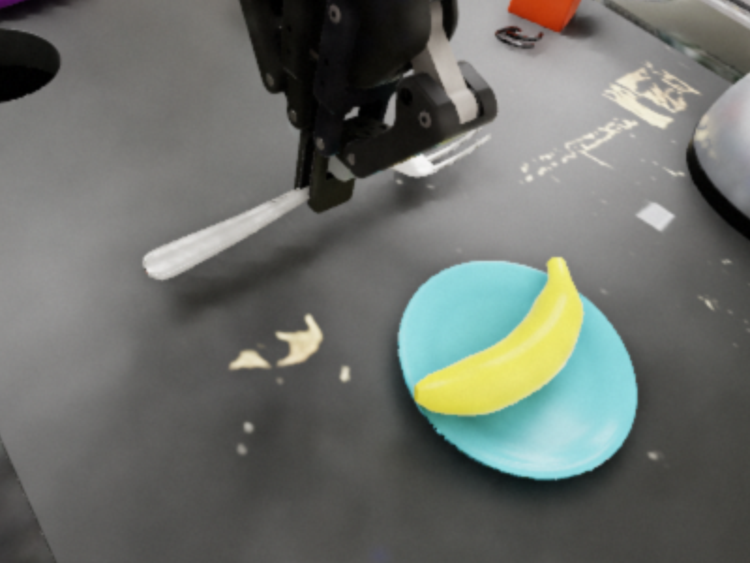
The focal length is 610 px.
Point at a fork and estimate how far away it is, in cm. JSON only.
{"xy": [177, 252], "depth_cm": 24.4}
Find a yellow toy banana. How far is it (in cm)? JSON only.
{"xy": [505, 372], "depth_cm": 22.2}
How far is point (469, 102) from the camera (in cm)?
19.0
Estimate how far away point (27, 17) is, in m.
0.362
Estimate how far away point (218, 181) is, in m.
0.298
